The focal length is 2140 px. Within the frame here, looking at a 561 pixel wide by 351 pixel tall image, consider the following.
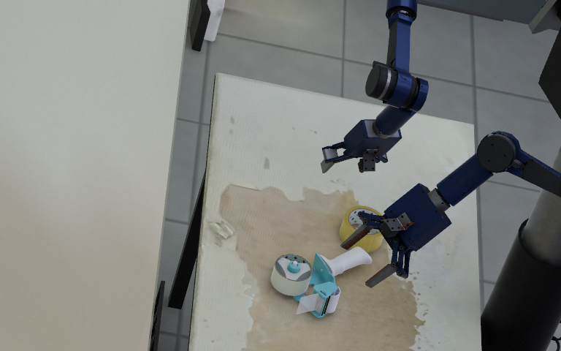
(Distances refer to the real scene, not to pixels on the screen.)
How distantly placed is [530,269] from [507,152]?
906 millimetres

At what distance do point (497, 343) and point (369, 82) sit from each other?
2.757 ft

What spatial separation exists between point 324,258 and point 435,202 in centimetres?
89.5

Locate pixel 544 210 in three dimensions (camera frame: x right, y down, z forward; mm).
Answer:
(536, 72, 4336)

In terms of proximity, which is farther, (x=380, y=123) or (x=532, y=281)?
(x=532, y=281)

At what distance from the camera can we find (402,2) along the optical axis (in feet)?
13.33

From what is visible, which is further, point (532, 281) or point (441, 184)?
point (532, 281)

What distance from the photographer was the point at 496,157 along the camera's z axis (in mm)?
3551

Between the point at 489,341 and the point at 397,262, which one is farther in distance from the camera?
the point at 489,341

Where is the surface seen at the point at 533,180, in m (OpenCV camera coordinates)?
(0.424, 0.009, 3.574)

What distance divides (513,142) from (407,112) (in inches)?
18.87

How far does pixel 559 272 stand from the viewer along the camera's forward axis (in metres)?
4.39

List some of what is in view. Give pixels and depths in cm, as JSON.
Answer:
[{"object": "pale angular scrap", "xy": [226, 232], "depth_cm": 457.3}]

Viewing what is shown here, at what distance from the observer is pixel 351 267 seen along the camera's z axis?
14.946ft

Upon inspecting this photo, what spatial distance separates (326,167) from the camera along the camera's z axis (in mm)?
4230

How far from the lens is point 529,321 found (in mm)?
4494

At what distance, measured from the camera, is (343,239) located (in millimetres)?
4639

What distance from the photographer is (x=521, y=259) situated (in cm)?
441.9
